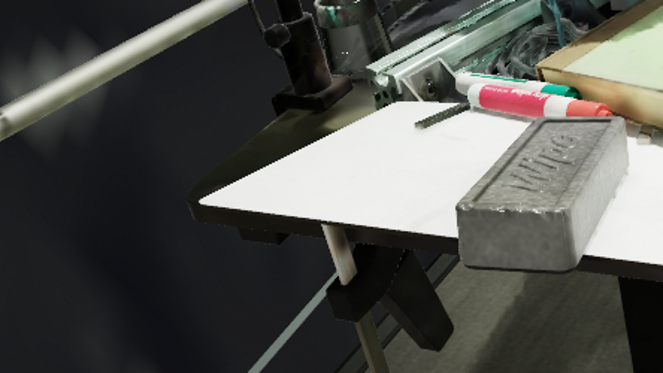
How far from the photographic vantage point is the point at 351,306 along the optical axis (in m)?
0.601

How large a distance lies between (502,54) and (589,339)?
1267 mm

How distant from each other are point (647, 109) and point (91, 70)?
87.2cm

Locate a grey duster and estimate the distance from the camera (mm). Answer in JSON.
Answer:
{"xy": [545, 185], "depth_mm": 375}

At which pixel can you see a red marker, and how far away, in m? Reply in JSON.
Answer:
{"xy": [518, 105], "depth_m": 0.557}

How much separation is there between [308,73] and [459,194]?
12.55 inches

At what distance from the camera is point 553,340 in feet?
6.005

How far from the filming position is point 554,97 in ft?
1.757

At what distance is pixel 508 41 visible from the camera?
2.352 feet

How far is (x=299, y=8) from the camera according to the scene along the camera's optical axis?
0.734m

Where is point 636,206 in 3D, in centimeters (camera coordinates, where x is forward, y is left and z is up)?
(40.2, -14.3, -1.1)

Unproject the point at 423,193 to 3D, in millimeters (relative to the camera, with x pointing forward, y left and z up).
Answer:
(468, -49, -4)

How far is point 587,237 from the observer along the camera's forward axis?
1.210 ft

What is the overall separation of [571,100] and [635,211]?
0.142 m

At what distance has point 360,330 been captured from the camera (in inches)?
24.52

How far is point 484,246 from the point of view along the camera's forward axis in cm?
36.5
